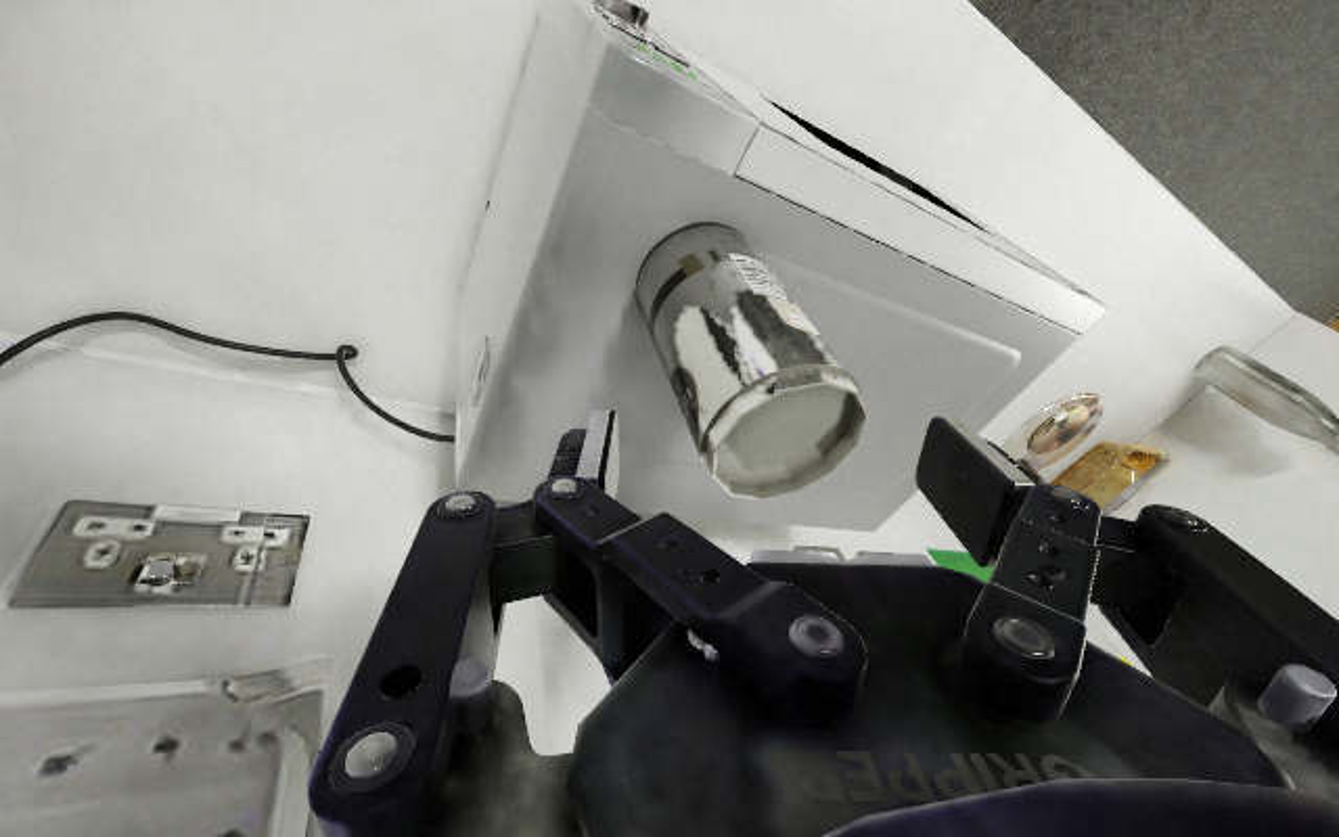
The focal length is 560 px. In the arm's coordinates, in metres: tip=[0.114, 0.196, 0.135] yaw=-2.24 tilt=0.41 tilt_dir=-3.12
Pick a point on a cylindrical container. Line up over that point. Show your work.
Cylindrical container: pixel (731, 346)
Spot straight below the gripper: (633, 210)
Offset right in the picture ~ 0.017 m
Offset up in the picture ~ -0.016 m
Picture right, in the arm's axes = (cos(yaw), sin(yaw)) = (cos(-2.24), sin(-2.24)) = (-0.620, -0.784)
Picture up, in the arm's axes = (-sin(yaw), cos(yaw)) = (0.784, -0.620)
Move = offset right * picture right + offset up * picture up = 0.017 * (-0.620, -0.784) + (-0.016) * (0.784, -0.620) = (-0.023, -0.003) m
Target = tip + move = (0.114, 0.196) + (-0.023, -0.003) = (0.091, 0.193) m
Distance to move = sqrt((-0.023)**2 + (-0.003)**2) = 0.023 m
Lined up already (within 0.02 m)? 0.023 >= 0.02, so no
